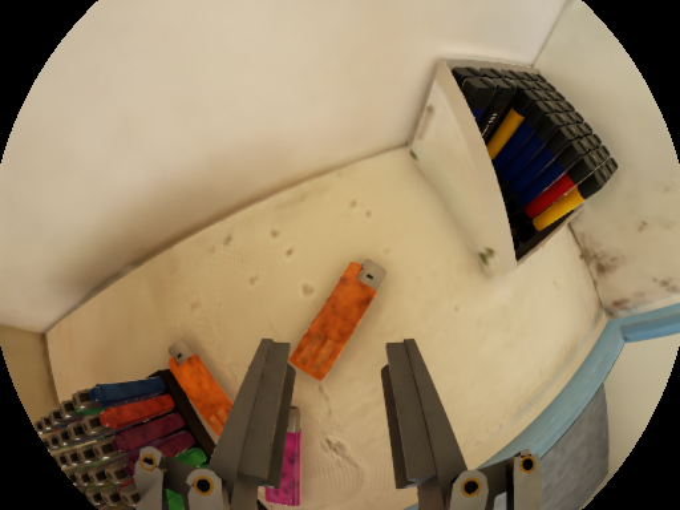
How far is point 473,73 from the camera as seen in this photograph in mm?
100

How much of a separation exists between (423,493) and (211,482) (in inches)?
2.45

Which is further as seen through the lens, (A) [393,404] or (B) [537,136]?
(B) [537,136]

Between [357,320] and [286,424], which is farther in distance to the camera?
[357,320]

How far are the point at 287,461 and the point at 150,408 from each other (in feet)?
0.282

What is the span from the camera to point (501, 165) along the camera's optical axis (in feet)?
0.513

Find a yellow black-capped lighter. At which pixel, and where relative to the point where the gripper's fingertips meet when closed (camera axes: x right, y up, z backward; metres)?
(571, 197), offset (0.154, 0.083, -0.006)

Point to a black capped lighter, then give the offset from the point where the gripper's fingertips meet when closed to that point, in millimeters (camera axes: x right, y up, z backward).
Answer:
(553,118), offset (138, 132, 4)

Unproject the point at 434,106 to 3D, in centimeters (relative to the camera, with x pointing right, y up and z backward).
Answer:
(6.2, 9.6, -12.9)

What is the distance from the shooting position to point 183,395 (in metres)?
0.121

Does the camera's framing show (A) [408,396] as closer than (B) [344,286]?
Yes

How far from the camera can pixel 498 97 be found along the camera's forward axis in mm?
107

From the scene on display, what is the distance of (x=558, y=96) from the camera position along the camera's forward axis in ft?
0.359

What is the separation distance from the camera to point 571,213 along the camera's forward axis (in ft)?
0.502

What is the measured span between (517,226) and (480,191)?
63 millimetres

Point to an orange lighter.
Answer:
(349, 291)

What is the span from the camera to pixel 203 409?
0.371 ft

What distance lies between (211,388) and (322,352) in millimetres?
75

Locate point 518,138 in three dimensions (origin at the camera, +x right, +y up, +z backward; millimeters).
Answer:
(129, 84, -127)

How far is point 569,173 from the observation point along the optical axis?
10.0 cm
